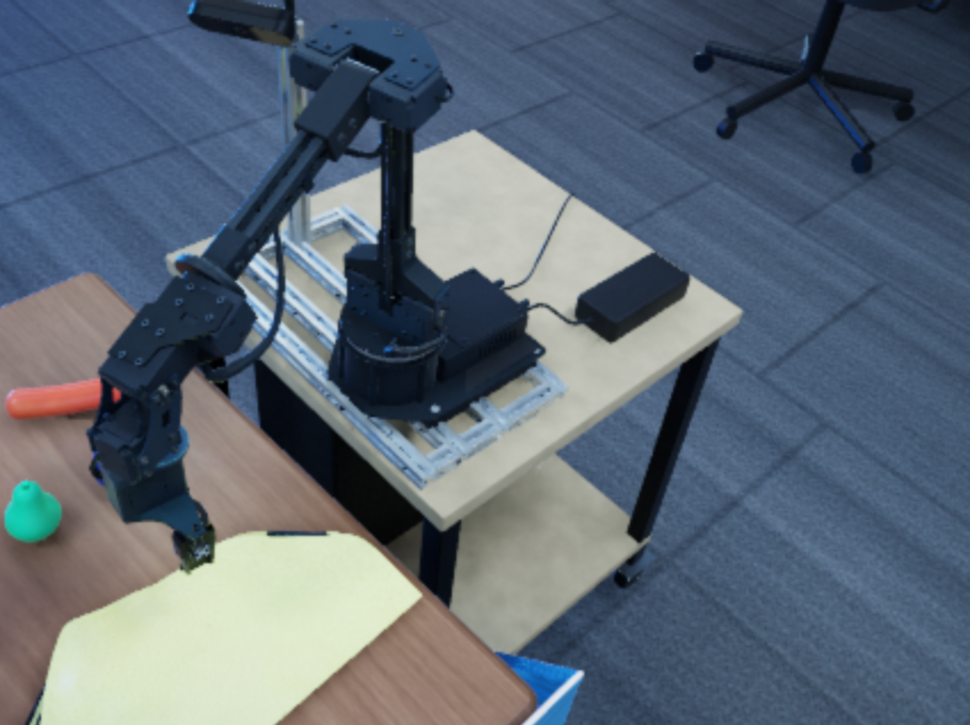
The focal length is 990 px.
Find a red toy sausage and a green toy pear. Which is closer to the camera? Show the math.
Red toy sausage: at (23, 409), depth ≈ 87.5 cm
Green toy pear: at (33, 518), depth ≈ 78.3 cm
Comparison: 78.3 < 87.5
Closer to the camera: green toy pear
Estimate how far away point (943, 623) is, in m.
1.65
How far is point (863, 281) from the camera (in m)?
2.29
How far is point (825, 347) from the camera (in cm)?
210.8
